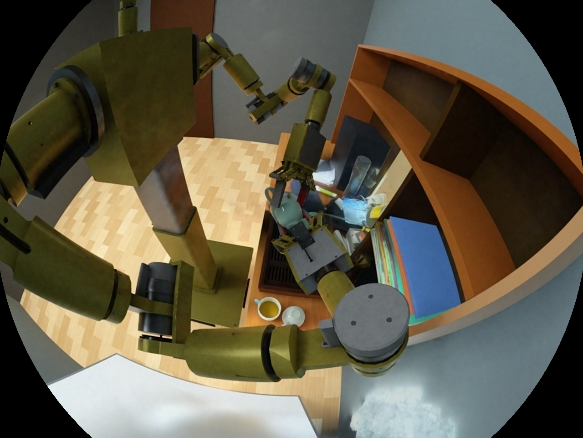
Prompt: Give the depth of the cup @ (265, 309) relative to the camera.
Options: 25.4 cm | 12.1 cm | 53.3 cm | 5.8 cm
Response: 53.3 cm

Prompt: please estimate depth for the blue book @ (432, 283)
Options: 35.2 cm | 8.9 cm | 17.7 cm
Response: 35.2 cm

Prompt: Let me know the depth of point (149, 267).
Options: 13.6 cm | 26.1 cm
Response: 26.1 cm

